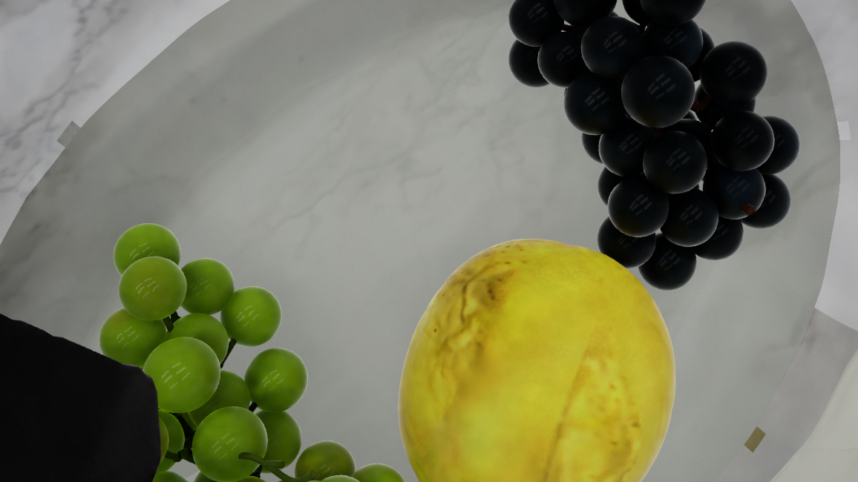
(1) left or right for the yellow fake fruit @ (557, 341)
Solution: right
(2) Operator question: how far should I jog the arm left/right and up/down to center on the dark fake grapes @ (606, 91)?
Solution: right: 2.9 cm, up: 0.1 cm
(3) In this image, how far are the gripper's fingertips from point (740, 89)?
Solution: 14.5 cm
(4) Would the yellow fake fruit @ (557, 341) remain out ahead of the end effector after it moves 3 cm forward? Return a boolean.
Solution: true
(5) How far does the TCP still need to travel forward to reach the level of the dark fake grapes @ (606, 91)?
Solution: 13.1 cm
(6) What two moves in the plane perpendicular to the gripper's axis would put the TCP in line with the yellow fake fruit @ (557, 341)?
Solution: right: 1.2 cm, down: 4.9 cm
